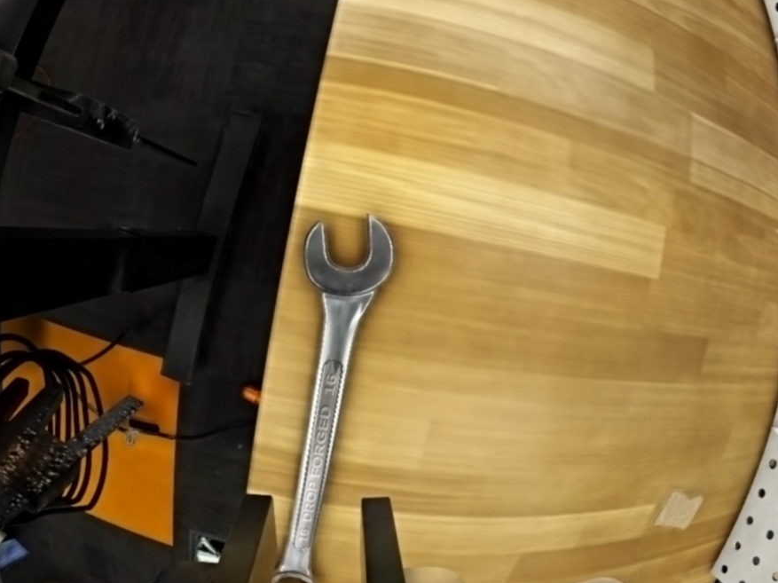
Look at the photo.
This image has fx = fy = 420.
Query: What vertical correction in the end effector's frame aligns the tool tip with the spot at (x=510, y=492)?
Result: The TCP, moving up or down in the gripper's frame to center on the spot at (x=510, y=492), needs to go 4.8 cm down.
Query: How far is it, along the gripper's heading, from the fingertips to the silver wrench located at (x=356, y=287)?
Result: Approximately 7.0 cm.
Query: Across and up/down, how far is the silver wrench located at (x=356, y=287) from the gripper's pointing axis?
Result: The gripper should go 1.2 cm right and 5.8 cm up.
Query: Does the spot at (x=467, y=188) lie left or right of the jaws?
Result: Right for the spot at (x=467, y=188).
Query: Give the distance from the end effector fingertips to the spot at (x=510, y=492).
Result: 13.0 cm away.
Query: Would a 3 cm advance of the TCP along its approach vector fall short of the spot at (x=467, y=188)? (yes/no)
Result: Yes.
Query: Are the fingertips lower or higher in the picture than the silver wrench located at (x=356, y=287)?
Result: The fingertips are lower in the picture.
